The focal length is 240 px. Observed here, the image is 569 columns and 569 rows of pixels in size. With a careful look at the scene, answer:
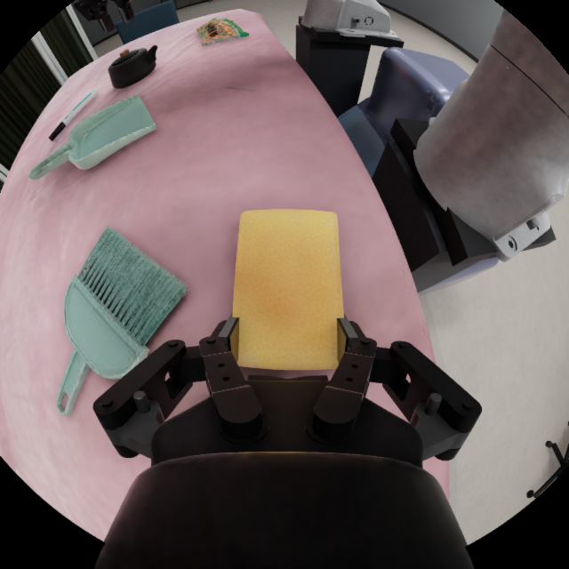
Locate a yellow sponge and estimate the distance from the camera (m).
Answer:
(278,259), 0.155 m

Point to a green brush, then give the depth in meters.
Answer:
(143, 294), 0.173 meters

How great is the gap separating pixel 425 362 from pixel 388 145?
243 mm

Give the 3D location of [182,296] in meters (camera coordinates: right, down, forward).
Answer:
(-0.078, 0.009, 0.176)

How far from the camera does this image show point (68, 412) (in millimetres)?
148

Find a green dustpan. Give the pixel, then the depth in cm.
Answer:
[132,124], 24.4 cm

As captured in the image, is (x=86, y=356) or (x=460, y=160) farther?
(x=86, y=356)

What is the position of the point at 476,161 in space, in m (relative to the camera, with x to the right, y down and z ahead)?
(0.148, -0.094, 0.128)

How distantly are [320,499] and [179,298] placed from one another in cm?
17.7

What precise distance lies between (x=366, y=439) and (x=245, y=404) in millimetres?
36

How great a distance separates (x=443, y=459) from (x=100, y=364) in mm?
241

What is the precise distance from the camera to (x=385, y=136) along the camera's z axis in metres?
0.408

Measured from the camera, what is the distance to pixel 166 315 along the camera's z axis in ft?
0.564

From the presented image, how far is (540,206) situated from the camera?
104mm

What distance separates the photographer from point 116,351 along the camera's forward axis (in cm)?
16.3

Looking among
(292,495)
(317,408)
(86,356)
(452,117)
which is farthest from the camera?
(86,356)

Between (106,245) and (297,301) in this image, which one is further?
(106,245)

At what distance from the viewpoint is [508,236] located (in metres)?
0.166

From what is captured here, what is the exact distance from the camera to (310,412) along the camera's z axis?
6.9 cm

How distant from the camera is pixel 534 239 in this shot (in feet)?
0.538

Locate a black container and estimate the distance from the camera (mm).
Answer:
[132,70], 260 mm
